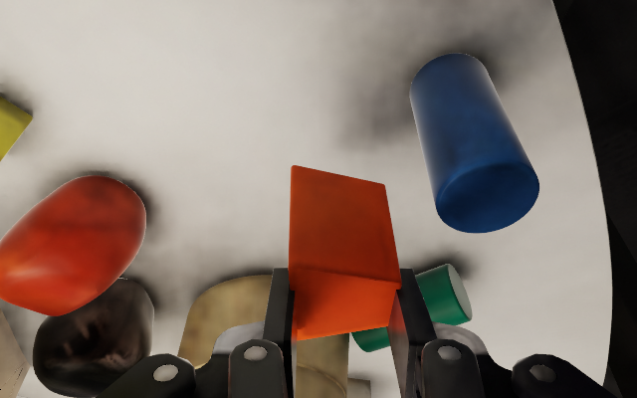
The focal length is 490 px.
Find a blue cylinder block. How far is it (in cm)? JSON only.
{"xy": [481, 155], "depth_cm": 13.2}
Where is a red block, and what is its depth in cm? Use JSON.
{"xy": [334, 236], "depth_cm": 13.9}
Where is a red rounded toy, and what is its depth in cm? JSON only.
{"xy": [75, 237], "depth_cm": 19.2}
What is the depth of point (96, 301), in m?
0.247
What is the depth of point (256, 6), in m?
0.163
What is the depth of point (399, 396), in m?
0.367
